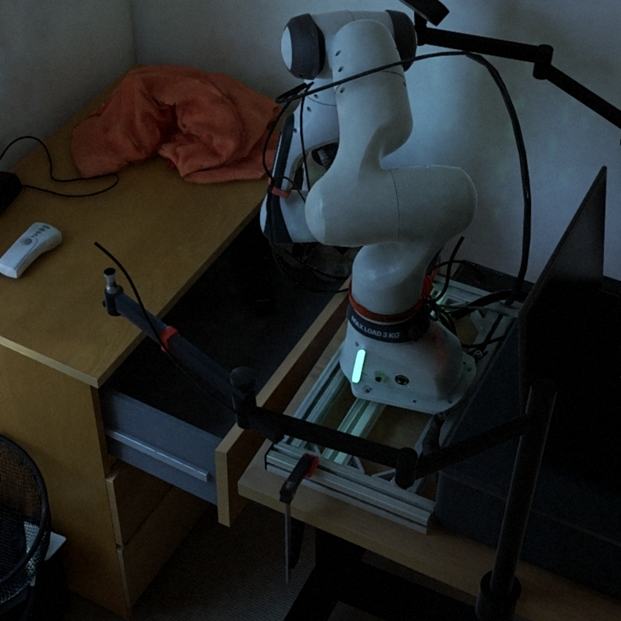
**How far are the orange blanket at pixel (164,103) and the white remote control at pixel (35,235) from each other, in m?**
0.38 meters

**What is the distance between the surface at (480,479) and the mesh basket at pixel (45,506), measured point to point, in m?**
0.88 meters

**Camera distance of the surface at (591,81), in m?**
2.30 meters

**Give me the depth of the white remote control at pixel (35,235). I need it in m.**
2.31 meters

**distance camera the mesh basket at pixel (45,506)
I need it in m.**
2.28 meters

